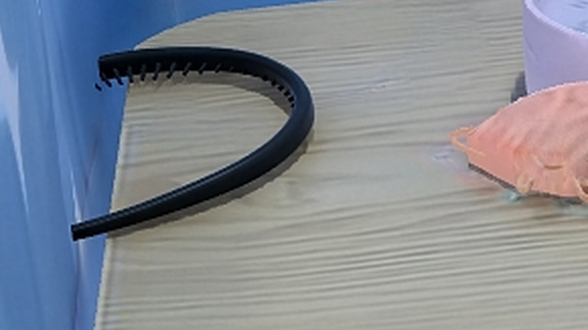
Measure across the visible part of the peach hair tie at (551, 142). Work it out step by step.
Actual size ≈ 3.5 cm
Edge pixels: (545, 192), (560, 85)
Apparent size = √((560 - 545)² + (192 - 85)²) = 108 px
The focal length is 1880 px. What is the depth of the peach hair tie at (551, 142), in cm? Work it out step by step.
Depth = focal length · actual size / apparent size = 1880 · 3.5 / 108 = 60.9 cm
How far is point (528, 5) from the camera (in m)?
0.661
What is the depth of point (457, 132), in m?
0.648
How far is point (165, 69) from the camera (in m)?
0.727
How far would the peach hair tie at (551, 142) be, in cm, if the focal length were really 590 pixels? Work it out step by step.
Depth = focal length · actual size / apparent size = 590 · 3.5 / 108 = 19.1 cm
